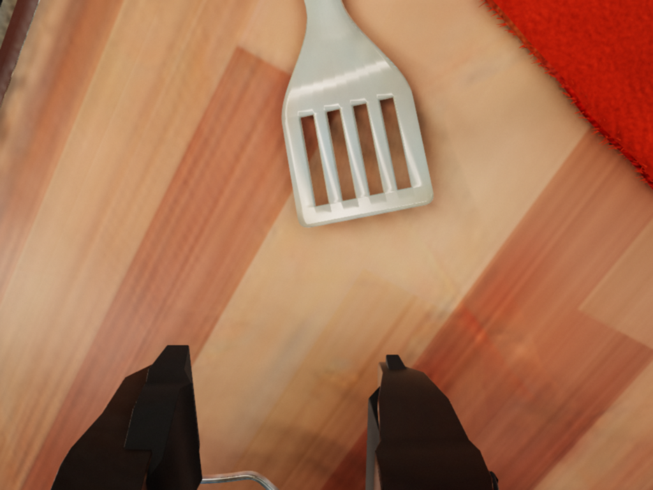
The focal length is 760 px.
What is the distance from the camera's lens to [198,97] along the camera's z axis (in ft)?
0.646

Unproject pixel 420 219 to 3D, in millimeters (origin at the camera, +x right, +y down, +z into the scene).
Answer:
(26, -7, 209)

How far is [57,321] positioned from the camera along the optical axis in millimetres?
230

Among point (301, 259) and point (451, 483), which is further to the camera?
point (301, 259)

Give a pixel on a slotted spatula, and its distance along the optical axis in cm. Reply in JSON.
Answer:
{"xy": [330, 64], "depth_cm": 18.8}

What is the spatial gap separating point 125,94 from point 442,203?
0.289ft

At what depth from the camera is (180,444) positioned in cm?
13.3

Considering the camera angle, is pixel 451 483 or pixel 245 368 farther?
pixel 245 368

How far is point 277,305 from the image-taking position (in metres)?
0.223

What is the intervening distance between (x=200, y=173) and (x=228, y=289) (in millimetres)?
36

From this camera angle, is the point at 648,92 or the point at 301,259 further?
the point at 301,259

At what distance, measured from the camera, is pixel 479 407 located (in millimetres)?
236

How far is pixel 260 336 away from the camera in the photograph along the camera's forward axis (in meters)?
0.229

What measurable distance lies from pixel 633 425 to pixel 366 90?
135 millimetres

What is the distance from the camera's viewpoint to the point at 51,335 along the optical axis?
9.17 inches

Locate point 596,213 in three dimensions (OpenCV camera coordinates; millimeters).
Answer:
(73, -8, 205)

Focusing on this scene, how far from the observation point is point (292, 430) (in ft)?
0.800

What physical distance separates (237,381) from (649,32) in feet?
0.492
